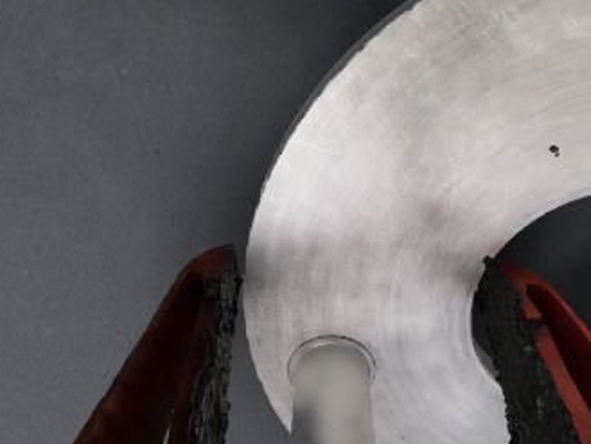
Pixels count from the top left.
### Is it more than 10 centimetres from the camera to the point at (336, 144)? Reply YES or NO.
NO

### What's the camera depth reading for the point at (403, 390) in cm? A rough figure will do. Write numbers in words.
Eleven centimetres

### For this image, is the point at (579, 20) less than 10 centimetres away from the camera? Reply YES or NO.
YES

### How far does the camera sit from the point at (347, 142) in cm? A rough figure will do. Write numbers in words.
Nine centimetres

### Does the point at (78, 40) fall at a range of less than 20 centimetres from the camera? Reply YES or NO.
YES

### i need the depth for the point at (273, 223)
(in cm) A rough figure will do. Write numbers in words.
Nine centimetres

### Tell me the distance between the camera and the point at (54, 20). (in cm) A rough figure will do. Write numbers in words.
Fifteen centimetres

